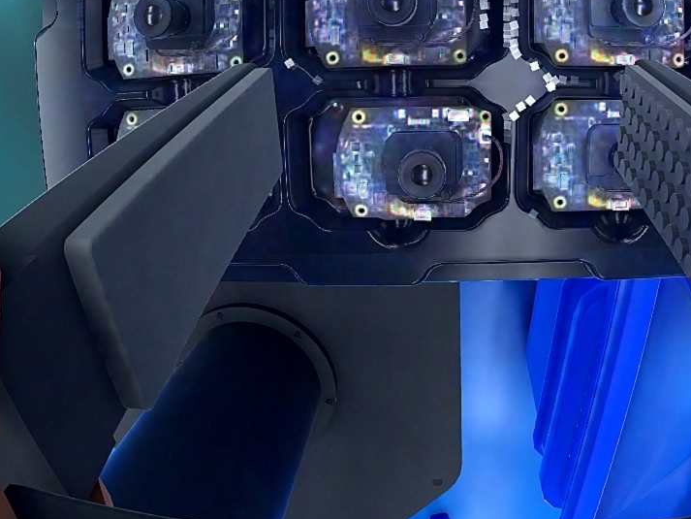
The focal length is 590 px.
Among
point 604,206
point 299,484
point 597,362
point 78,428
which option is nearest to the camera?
point 78,428

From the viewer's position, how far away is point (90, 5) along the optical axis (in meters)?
0.192

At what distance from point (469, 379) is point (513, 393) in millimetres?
91

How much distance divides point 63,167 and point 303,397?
0.423 m

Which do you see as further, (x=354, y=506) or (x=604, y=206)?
(x=354, y=506)

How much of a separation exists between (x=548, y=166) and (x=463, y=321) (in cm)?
88.2

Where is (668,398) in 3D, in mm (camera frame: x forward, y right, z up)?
(541, 328, -155)

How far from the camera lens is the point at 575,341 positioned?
0.635 meters

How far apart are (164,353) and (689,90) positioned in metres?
0.077

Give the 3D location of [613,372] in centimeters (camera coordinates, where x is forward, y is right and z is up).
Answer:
(49.7, 24.1, -10.9)

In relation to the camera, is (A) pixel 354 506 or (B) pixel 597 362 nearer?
(B) pixel 597 362

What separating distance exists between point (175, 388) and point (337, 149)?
1.264 ft

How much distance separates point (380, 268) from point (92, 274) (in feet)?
0.526

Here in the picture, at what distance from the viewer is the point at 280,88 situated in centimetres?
19.1

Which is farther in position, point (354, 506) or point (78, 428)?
point (354, 506)

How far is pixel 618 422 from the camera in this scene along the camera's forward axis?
0.514 metres

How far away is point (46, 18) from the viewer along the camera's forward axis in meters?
0.202

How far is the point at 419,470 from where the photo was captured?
693 millimetres

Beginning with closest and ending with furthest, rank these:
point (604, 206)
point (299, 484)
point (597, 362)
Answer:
1. point (604, 206)
2. point (597, 362)
3. point (299, 484)

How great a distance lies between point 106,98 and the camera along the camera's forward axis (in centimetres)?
20.0

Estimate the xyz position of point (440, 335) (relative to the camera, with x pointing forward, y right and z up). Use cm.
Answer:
(62.6, 10.0, -8.2)

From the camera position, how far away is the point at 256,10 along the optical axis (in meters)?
0.193

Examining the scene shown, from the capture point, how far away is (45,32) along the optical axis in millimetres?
195
